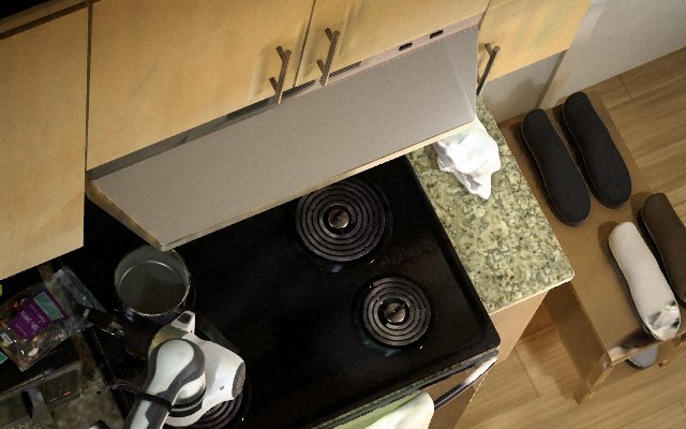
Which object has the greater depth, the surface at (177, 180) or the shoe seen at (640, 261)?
the shoe seen at (640, 261)
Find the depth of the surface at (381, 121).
around 4.10 m
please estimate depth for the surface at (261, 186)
around 4.04 m
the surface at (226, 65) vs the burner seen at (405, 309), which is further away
the burner seen at (405, 309)
